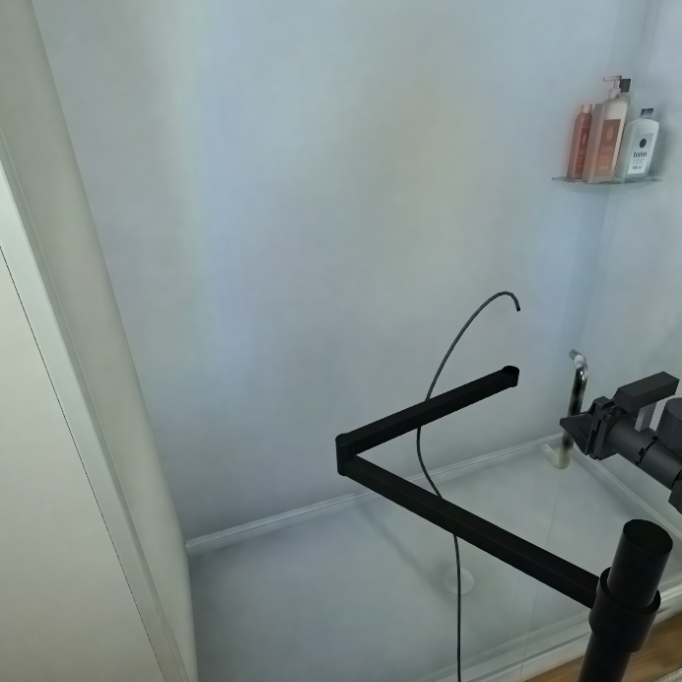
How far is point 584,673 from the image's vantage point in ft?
1.47

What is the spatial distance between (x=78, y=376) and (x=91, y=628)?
1.538 ft

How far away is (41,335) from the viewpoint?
61.5 centimetres

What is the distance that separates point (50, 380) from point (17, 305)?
10.5cm

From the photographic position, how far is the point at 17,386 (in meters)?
0.63

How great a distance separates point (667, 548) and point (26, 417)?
2.299 feet

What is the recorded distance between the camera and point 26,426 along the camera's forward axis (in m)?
0.66

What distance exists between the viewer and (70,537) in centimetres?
74.8

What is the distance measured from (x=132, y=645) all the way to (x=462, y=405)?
2.383 ft

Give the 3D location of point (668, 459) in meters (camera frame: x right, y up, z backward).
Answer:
(0.435, -0.159, -0.663)

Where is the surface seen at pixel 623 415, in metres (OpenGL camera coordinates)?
(0.412, -0.110, -0.730)

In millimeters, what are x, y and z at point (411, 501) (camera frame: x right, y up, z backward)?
(73, -165, -517)

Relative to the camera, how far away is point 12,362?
2.024ft

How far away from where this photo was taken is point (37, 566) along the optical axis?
75.1 cm

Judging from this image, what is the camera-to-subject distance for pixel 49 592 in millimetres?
778

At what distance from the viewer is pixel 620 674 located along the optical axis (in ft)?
1.39
